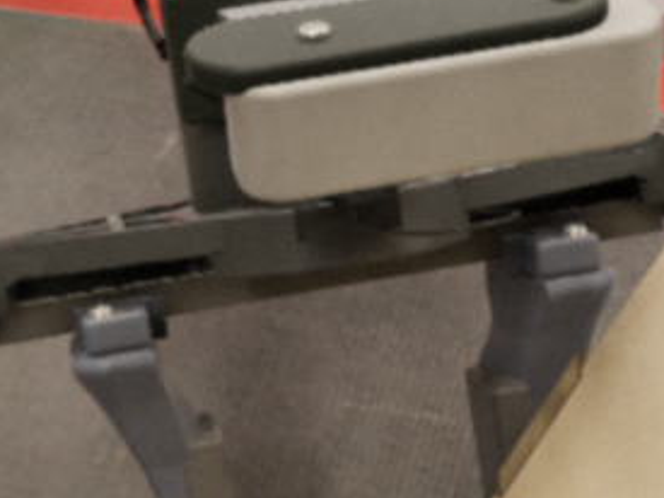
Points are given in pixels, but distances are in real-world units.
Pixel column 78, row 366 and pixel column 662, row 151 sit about 139 mm from each other.
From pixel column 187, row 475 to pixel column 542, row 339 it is 84 mm.
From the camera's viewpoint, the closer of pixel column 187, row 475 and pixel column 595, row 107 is pixel column 595, row 107.
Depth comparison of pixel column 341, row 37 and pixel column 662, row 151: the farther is pixel column 662, row 151.
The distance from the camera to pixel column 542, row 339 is 343 mm.
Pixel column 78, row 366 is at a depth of 325 mm.
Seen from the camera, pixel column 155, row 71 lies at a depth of 519 mm.
